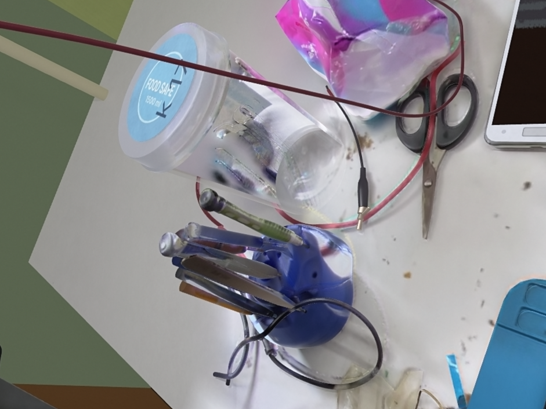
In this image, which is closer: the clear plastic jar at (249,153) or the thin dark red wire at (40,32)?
The thin dark red wire.

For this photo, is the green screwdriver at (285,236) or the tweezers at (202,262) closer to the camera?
The tweezers.

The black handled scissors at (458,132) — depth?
333 mm.

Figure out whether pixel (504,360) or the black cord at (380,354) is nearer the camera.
Pixel (504,360).

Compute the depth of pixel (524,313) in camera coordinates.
272 mm.

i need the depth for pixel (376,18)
338 mm.

